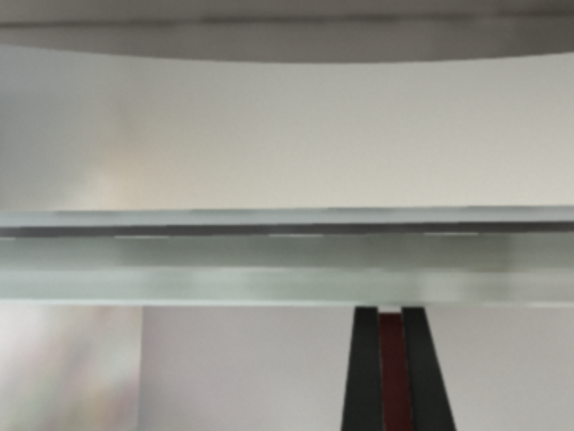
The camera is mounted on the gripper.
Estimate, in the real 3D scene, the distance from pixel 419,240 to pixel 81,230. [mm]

56mm or so.

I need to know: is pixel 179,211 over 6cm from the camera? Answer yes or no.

yes

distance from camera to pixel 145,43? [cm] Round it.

Pixel 145,43 sits about 9cm away.

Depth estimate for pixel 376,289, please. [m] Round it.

Approximately 0.13m.

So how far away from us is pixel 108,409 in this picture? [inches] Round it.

I'd say 40in.

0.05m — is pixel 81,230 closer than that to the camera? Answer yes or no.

no

